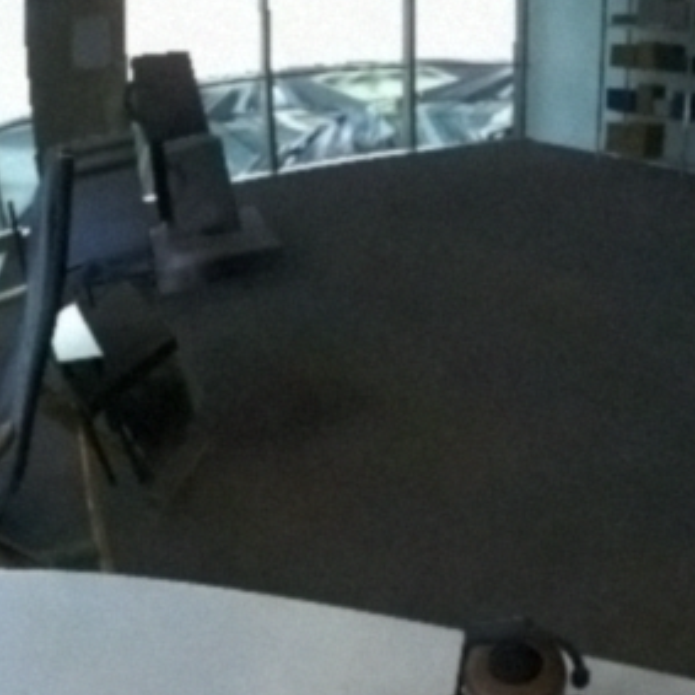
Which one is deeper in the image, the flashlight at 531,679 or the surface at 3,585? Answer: The surface at 3,585.
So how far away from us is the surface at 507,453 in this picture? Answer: About 143 centimeters.
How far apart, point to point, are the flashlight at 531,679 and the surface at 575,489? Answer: About 128 centimeters.
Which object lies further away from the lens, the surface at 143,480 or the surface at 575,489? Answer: The surface at 143,480.
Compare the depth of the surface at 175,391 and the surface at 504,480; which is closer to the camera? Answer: The surface at 504,480.
